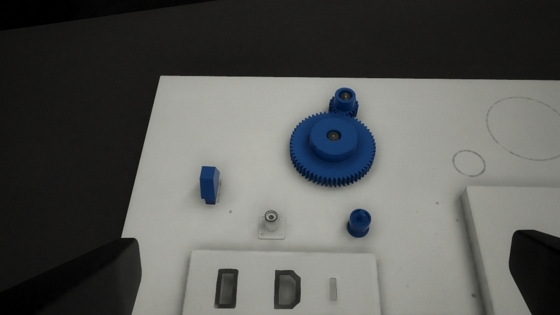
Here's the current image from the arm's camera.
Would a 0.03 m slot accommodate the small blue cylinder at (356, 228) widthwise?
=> Yes.
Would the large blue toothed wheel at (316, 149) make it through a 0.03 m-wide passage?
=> No.
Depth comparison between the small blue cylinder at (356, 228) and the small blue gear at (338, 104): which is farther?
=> The small blue gear.
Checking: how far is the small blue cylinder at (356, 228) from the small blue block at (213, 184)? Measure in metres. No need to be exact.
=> 0.10 m.
